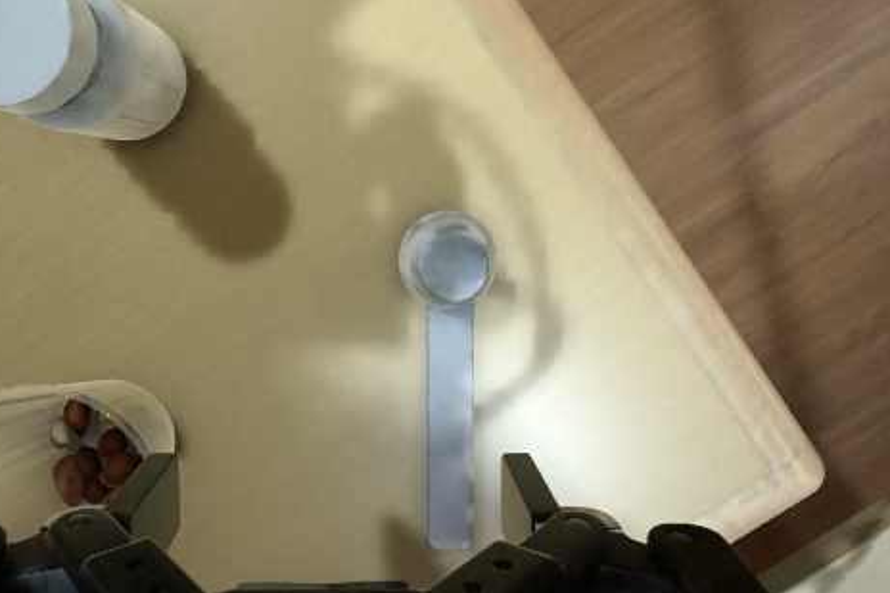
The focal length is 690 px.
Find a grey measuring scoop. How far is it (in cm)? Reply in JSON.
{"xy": [459, 252], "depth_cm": 25.8}
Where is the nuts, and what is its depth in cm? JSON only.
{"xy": [73, 476], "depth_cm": 29.1}
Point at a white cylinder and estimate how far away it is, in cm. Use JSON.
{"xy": [20, 37], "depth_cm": 19.0}
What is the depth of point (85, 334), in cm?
29.8
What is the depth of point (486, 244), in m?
0.27
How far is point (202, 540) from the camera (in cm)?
30.5
